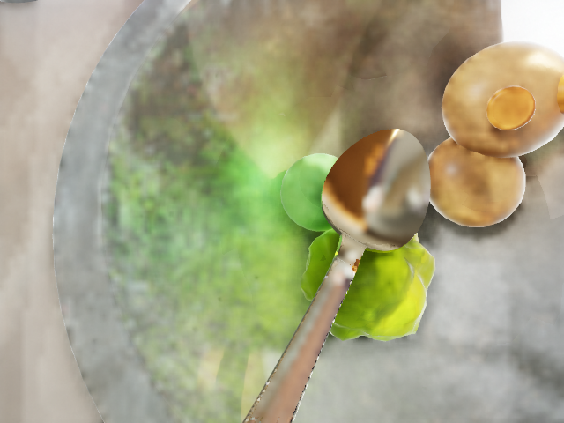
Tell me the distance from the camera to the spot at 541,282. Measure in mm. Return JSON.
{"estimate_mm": 119}
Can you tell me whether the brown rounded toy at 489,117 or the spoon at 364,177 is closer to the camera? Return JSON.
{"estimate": "brown rounded toy"}
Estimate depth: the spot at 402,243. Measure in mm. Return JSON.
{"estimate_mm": 110}
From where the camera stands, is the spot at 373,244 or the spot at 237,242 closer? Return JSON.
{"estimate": "spot at 373,244"}
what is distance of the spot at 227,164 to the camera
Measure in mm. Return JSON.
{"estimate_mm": 132}
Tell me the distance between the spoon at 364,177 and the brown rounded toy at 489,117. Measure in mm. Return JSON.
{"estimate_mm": 39}
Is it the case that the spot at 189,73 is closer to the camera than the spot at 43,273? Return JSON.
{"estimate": false}
